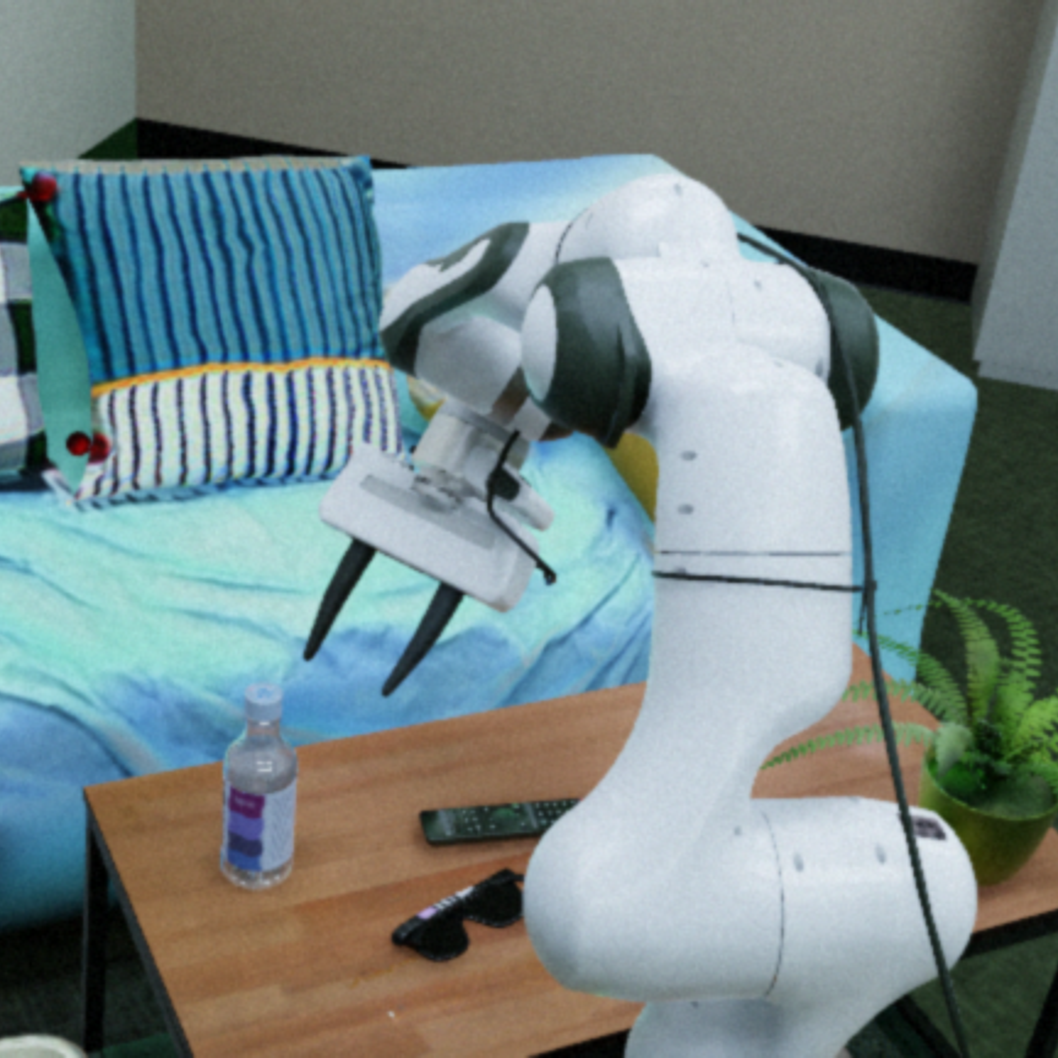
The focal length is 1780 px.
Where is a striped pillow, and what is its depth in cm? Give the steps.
Position in the image: (202, 309)
Opposite edges: (194, 159), (232, 479)
Span in the image = √((232 - 194)² + (479 - 159)²) = 322 px
True span ≈ 42.6 cm
Distance from the camera = focal length × true span / span in the image = 1780 × 42.6 / 322 = 235.5 cm
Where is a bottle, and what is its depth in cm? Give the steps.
Position in the image: (270, 799)
Opposite edges: (222, 798), (295, 801)
Span in the image = √((295 - 222)² + (801 - 798)²) = 73 px
True span ≈ 6.4 cm
Distance from the camera = focal length × true span / span in the image = 1780 × 6.4 / 73 = 156.1 cm
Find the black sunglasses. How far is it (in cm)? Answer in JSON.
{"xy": [422, 934], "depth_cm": 157.5}
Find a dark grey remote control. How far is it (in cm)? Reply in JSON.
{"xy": [471, 816], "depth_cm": 170.4}
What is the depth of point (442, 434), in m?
1.501
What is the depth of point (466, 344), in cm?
140.1
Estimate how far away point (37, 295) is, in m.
2.388
